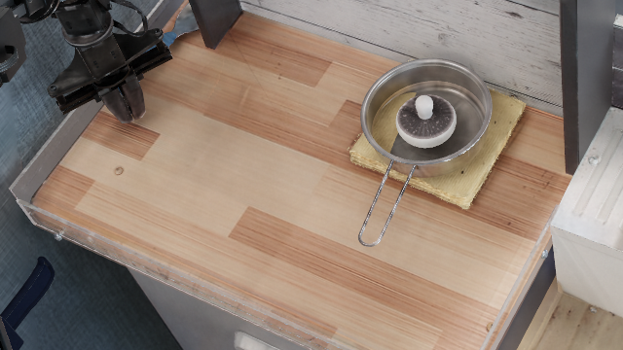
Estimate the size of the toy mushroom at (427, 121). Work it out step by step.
True size ≈ 4.5 cm
Edge pixels: (396, 121), (456, 121)
Apparent size = 456 − 396 = 60 px
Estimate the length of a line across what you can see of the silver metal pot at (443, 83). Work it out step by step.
True size ≈ 8.4 cm
Edge pixels: (364, 97), (435, 176)
Apparent size = √((435 − 364)² + (176 − 97)²) = 106 px
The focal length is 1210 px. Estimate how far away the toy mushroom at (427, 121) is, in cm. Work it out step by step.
Distance from the camera = focal length × true size ÷ apparent size = 1210 × 4.5 ÷ 60 = 90.8 cm
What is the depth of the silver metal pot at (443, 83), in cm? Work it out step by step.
Distance from the camera = focal length × true size ÷ apparent size = 1210 × 8.4 ÷ 106 = 95.9 cm
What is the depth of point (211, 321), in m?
1.038
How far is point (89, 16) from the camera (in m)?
0.889
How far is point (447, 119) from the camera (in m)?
0.908
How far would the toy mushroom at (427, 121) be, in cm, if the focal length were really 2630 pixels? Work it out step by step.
Distance from the camera = focal length × true size ÷ apparent size = 2630 × 4.5 ÷ 60 = 197.2 cm
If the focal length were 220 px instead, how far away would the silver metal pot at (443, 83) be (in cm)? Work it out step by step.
Distance from the camera = focal length × true size ÷ apparent size = 220 × 8.4 ÷ 106 = 17.4 cm
